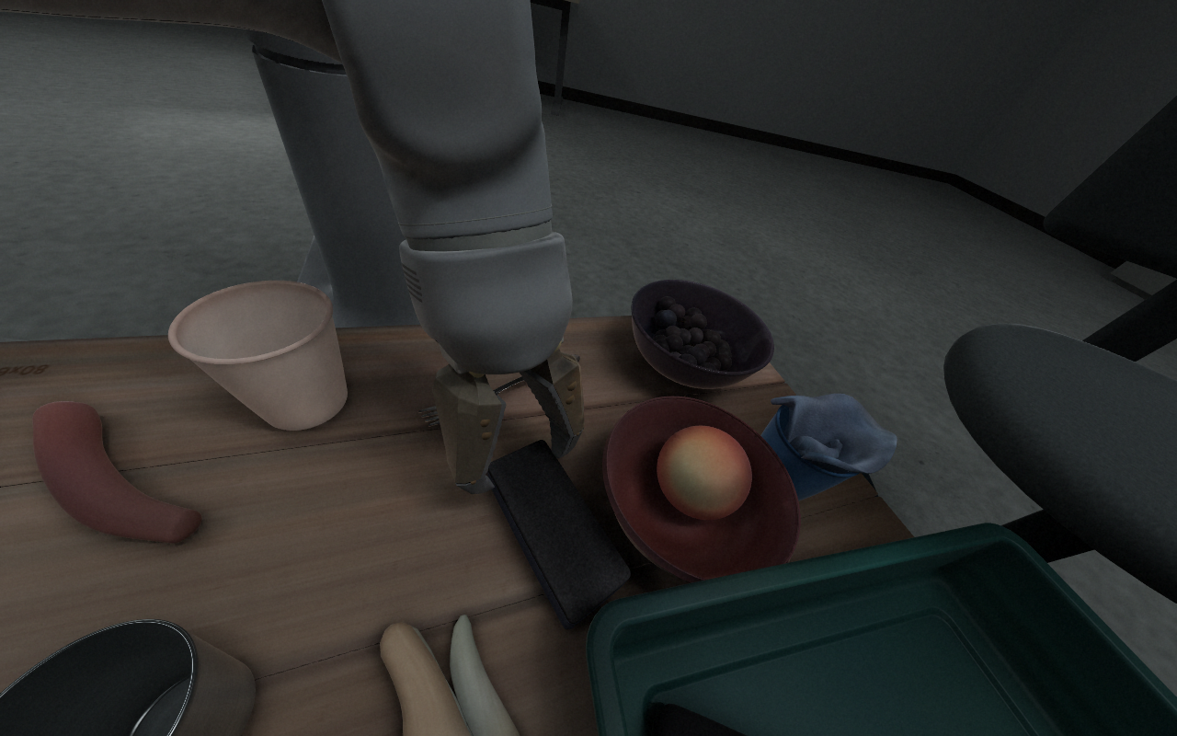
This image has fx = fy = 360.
the black eraser_width ... 5.6 cm.
the black eraser z distance from camera ... 24.5 cm.
lens-to-reddish curved cylinder distance ... 22.1 cm.
length (the black eraser) ... 12.2 cm.
